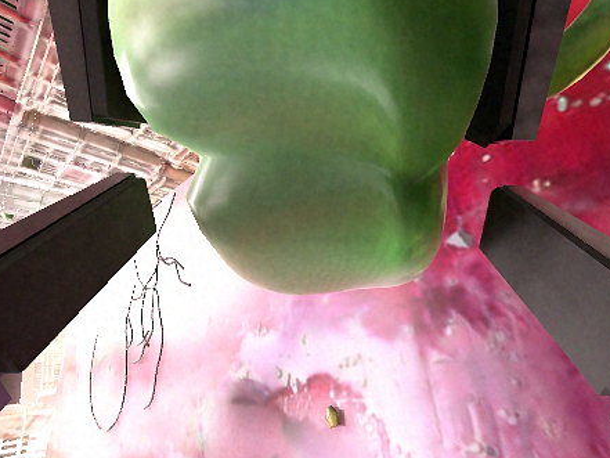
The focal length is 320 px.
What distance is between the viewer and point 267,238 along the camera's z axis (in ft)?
0.201

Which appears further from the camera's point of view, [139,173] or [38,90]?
[139,173]

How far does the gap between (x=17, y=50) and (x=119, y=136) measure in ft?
0.767

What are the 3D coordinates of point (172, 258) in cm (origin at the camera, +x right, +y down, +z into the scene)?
(-20.8, 4.6, 52.1)

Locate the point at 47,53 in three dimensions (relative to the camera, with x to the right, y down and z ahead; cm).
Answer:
(-40.2, -27.6, 53.0)

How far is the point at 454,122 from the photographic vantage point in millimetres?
42

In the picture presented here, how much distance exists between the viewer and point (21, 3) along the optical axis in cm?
46.9

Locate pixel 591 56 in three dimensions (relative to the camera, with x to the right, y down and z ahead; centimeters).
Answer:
(5.8, -3.5, 6.3)

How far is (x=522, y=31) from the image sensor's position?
0.051 meters

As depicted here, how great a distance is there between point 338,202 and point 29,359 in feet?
0.163

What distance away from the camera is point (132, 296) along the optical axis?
60.9 centimetres

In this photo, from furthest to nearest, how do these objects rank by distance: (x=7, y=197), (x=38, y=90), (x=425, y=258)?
(x=7, y=197) → (x=38, y=90) → (x=425, y=258)

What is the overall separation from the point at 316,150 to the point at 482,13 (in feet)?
0.087

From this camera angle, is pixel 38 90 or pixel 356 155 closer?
pixel 356 155

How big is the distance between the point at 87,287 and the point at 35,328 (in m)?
0.011

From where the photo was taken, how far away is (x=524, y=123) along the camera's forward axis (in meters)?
0.054

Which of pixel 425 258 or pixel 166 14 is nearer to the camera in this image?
pixel 166 14

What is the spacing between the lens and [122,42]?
47mm

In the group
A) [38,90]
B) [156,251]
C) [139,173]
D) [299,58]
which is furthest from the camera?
[139,173]

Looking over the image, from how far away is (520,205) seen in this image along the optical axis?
0.062 meters

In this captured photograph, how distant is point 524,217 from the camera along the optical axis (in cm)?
6.1

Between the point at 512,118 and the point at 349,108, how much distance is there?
0.034 metres

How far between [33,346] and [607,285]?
8.1 centimetres
